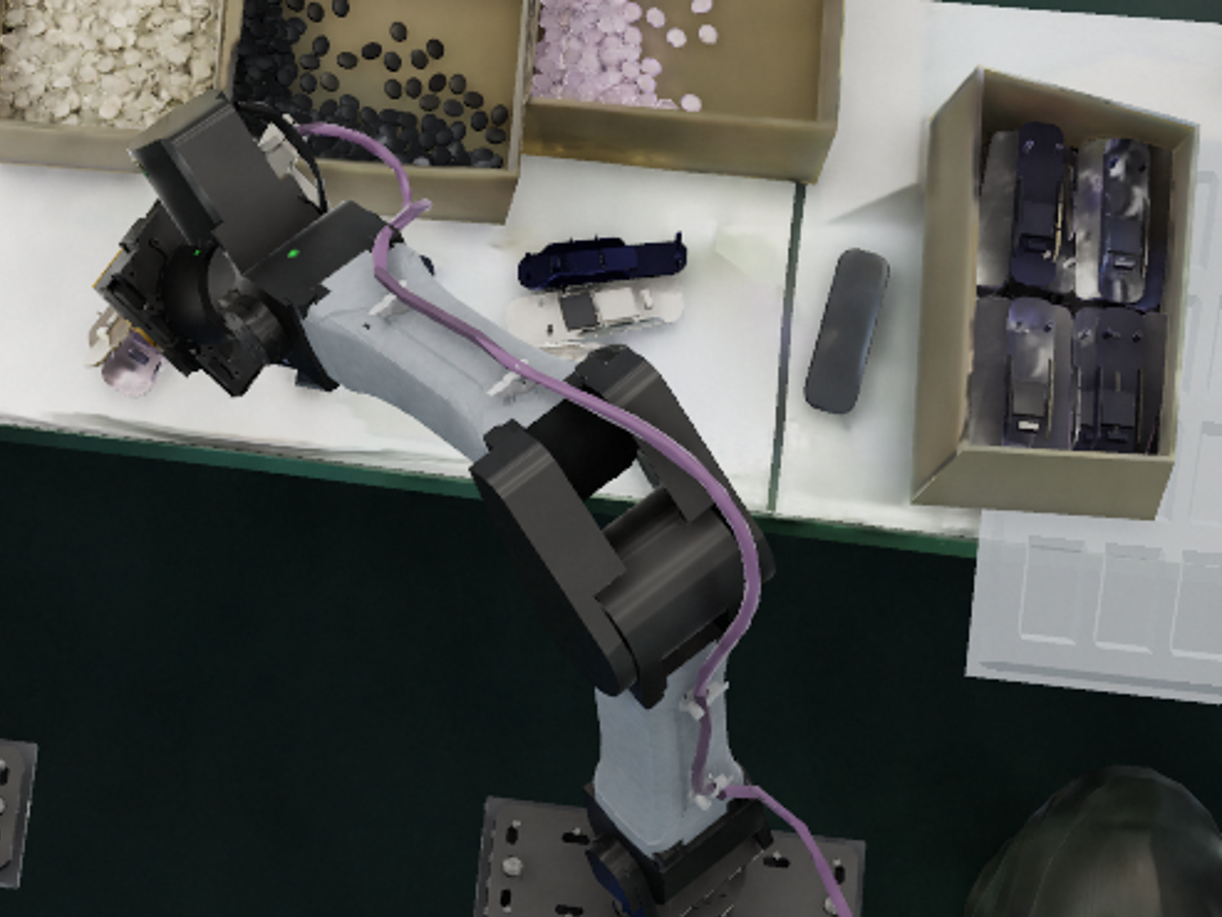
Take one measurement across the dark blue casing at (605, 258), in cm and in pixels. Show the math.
Actual span ≈ 9.7 cm
Edge pixels: (518, 267), (686, 251)
Span in pixels = √((686 - 518)² + (267 - 251)²) = 169 px
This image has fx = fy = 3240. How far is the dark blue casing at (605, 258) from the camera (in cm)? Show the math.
Distance from the camera = focal length · actual span / span in pixels = 3240 · 9.7 / 169 = 186.0 cm
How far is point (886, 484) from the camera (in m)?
1.855
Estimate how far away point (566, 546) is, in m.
1.395
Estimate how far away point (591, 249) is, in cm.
188.6
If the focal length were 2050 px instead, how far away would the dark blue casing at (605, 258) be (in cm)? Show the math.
Distance from the camera = focal length · actual span / span in pixels = 2050 · 9.7 / 169 = 117.7 cm
